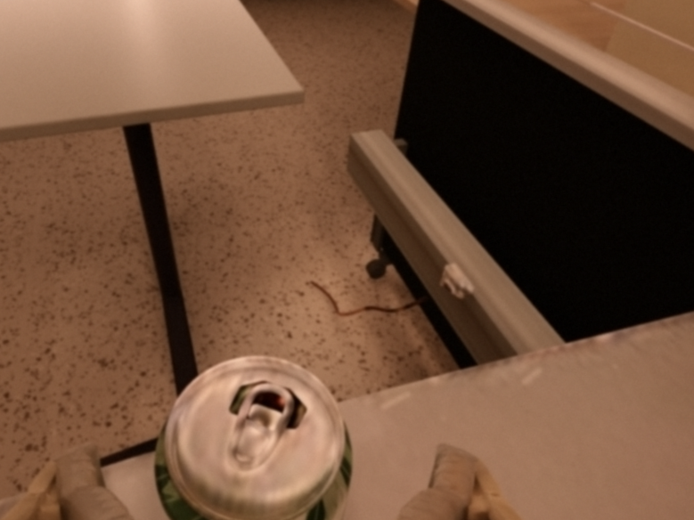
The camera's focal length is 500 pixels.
The distance from the fingertips to the spot at x=350, y=415 is 11.9 cm.
Relative to the jaws, the side-to-side position of the spot at x=639, y=353 is 23.2 cm to the right.
The gripper's remaining advance to be level with the spot at x=639, y=353 is 14.2 cm.
